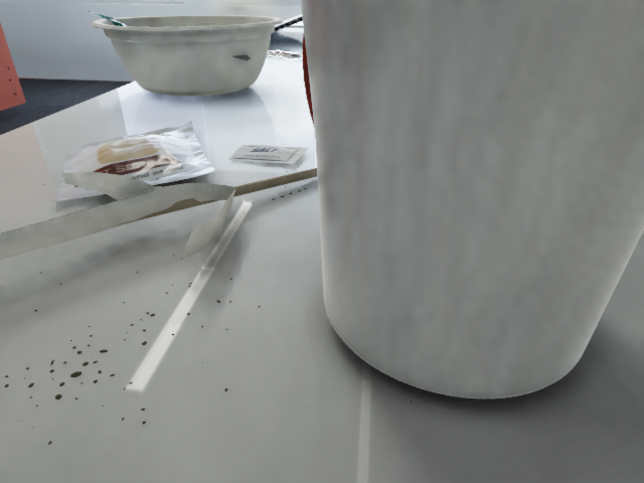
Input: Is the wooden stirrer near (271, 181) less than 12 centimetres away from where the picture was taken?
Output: no
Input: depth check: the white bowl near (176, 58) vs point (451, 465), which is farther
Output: the white bowl near (176, 58)
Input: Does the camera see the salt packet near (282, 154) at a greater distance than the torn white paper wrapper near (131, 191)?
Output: yes
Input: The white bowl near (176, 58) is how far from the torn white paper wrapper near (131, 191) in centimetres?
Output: 20.1 centimetres
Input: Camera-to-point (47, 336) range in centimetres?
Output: 12.2 centimetres
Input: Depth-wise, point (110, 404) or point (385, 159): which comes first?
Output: point (385, 159)
